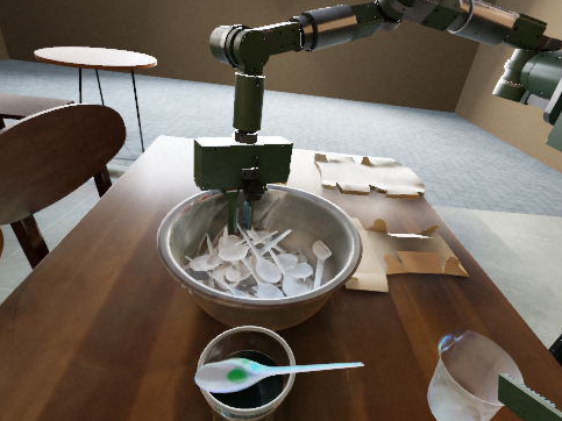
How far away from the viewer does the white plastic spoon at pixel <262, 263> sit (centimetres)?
52.1 cm
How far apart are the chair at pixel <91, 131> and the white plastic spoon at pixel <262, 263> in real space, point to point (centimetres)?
62.7 cm
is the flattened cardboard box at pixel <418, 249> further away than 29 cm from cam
yes
